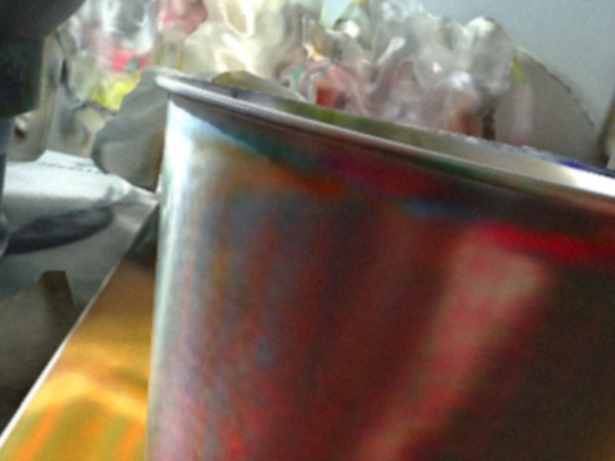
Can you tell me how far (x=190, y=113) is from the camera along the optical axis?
104 mm

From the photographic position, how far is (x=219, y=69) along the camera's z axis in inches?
26.54

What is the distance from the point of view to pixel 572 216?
8.1 centimetres

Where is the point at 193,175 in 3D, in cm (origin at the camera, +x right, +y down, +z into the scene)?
(-1.9, -0.9, 10.4)

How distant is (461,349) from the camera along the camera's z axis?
0.288 feet

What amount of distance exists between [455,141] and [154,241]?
153 mm

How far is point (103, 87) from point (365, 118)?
0.566 metres

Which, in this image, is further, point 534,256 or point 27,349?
point 27,349

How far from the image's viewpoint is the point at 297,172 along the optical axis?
8.8 cm

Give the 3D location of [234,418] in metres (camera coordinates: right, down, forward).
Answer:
(-0.012, 0.031, 0.104)

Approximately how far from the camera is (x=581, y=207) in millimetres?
81

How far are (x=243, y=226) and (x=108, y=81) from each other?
652 mm

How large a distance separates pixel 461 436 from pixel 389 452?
1.1cm

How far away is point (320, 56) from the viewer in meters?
0.738

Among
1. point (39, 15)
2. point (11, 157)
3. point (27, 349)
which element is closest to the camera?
point (27, 349)

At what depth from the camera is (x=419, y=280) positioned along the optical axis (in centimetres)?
8.6

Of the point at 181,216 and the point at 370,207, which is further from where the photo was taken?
the point at 181,216
